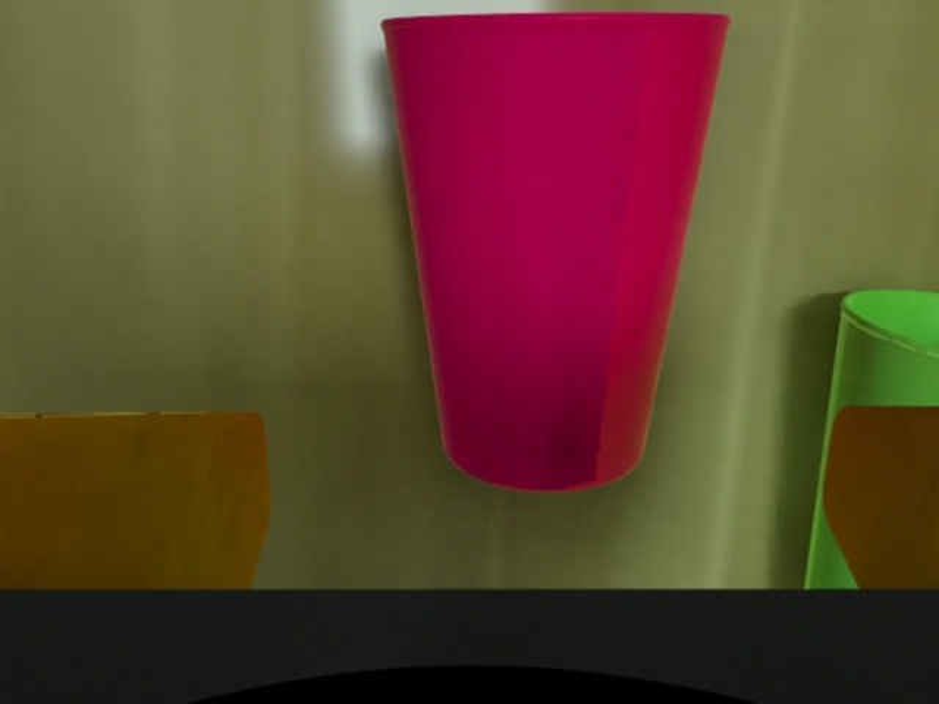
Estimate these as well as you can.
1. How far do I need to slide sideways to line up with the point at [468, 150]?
left: 1.0 cm
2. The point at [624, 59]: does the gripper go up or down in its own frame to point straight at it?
up
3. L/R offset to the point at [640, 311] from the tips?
right: 1.9 cm
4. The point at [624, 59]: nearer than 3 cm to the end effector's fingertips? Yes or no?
no
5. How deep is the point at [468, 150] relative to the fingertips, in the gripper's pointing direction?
roughly 4.2 cm
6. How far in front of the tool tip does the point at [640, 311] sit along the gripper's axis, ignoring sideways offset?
roughly 4.6 cm
